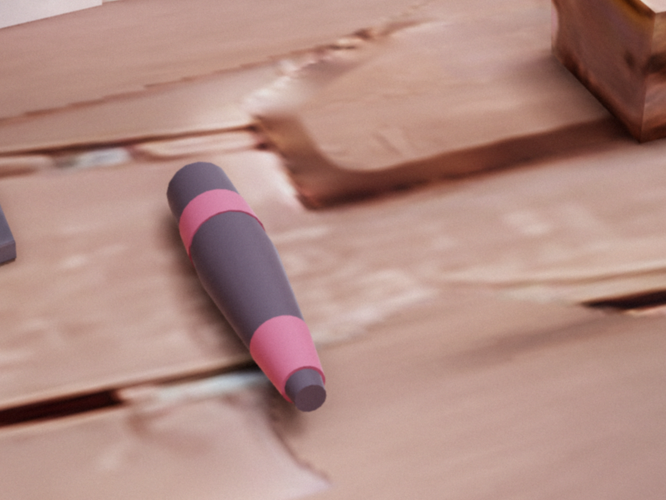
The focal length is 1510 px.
Q: Please report the distance between the lens and the screwdriver handle at (259, 318). [mm] Answer in JSON.
A: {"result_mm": 469}
Q: Report the depth value at the spot at pixel (303, 373). [mm] Answer in JSON.
A: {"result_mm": 449}
Q: Which has more distance from the camera: the spot at pixel (609, 72) or the spot at pixel (262, 366)? Answer in JSON.
A: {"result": "spot at pixel (609, 72)"}
Q: What's the distance from my viewpoint to the spot at pixel (281, 383)? [mm] Answer in JSON.
A: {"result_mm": 450}
Q: Give me the depth of the spot at pixel (260, 350). [mm] Answer in JSON.
A: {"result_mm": 462}
Q: In this picture, how far from the camera is the spot at pixel (249, 243)? [mm] Answer in JSON.
A: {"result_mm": 496}
Q: How far back from the lens is the spot at pixel (271, 251)? [mm] Answer in JSON.
A: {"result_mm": 498}
Q: Give me the direct distance from the spot at pixel (260, 350) to the spot at pixel (249, 243). [mm] Answer in JSON.
A: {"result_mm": 48}
